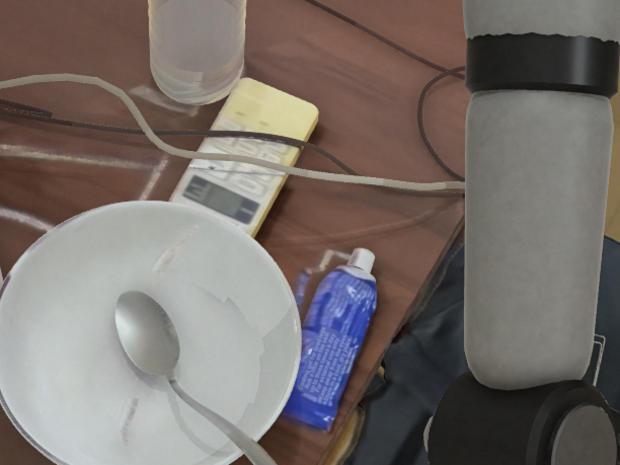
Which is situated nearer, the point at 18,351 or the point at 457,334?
the point at 18,351

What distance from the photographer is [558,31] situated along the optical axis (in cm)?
69.1

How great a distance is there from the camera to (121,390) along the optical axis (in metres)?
1.002

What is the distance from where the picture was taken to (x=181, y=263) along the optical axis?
1.017 metres

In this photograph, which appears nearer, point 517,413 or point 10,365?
point 517,413

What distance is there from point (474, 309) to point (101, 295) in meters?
0.361

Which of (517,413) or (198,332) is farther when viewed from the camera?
(198,332)

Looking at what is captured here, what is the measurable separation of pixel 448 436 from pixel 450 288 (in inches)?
14.39

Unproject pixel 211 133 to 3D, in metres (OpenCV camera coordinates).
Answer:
(-0.062, -0.063, 1.074)

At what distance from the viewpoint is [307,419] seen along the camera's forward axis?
100.5 cm

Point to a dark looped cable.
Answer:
[315, 3]

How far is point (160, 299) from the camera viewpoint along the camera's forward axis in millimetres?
1023

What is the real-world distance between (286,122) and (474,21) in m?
0.388

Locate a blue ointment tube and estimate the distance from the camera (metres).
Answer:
(347, 288), 1.034 metres

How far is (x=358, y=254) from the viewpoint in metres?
1.044

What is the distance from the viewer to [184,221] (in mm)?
1000

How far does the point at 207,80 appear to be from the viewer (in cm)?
108.0

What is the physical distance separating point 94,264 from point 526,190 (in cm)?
38.4

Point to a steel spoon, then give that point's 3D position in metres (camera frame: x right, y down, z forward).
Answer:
(154,358), at (-0.091, 0.074, 1.003)

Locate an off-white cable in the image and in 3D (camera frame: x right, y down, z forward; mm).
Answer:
[454, 184], at (90, -30, 1071)

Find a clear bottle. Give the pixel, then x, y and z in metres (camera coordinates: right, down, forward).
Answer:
(200, 30), at (-0.067, -0.122, 1.033)

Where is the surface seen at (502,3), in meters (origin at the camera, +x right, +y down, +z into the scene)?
(0.078, -0.093, 0.696)
